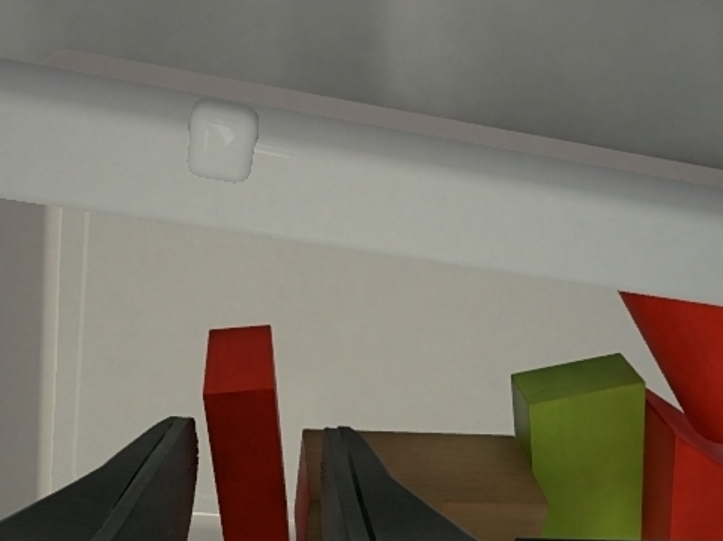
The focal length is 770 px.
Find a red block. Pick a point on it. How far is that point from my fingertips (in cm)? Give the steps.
Where the fingertips would meet: pixel (262, 420), depth ≈ 14.3 cm
Red block: pixel (253, 386), depth ≈ 14.0 cm
Forward = object depth - fingertip depth = 14.0 - 14.3 = -0.3 cm
Right of the fingertips ≈ -0.1 cm
Down from the fingertips ≈ -0.6 cm
Straight-line distance = √(forward² + right² + down²) = √((-0.3)² + (-0.1)² + (-0.6)²) = 0.7 cm
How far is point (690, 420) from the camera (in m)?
0.168
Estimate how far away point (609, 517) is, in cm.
18.0
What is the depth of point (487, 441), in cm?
17.8
